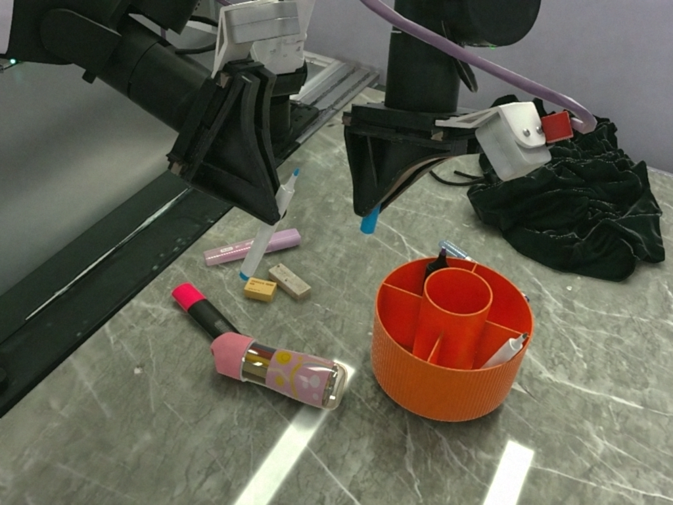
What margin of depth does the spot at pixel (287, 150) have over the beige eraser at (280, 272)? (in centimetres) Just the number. 21.4
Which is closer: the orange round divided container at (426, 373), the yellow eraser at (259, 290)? orange round divided container
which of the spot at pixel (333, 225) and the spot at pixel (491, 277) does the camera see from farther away spot at pixel (333, 225)
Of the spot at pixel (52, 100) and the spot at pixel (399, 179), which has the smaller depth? spot at pixel (399, 179)
